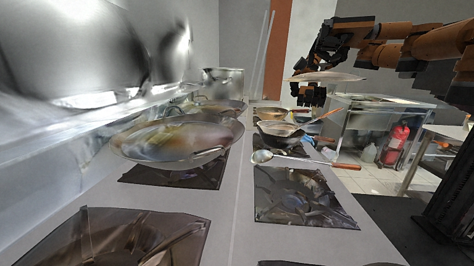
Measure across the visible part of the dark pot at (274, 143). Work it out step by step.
True span ≈ 21.5 cm
Opposite edges: (260, 136), (301, 139)
Apparent span = sqrt((301 - 260)^2 + (139 - 136)^2) = 41 px
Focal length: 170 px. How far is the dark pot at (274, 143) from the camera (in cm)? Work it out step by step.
Depth = focal length * true span / apparent span = 170 * 21.5 / 41 = 89.1 cm
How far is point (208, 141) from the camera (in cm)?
54.5
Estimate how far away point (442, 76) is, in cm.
69.0
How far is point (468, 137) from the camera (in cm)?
78.2
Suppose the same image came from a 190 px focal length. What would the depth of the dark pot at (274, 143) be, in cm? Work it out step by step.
Depth = focal length * true span / apparent span = 190 * 21.5 / 41 = 99.6 cm
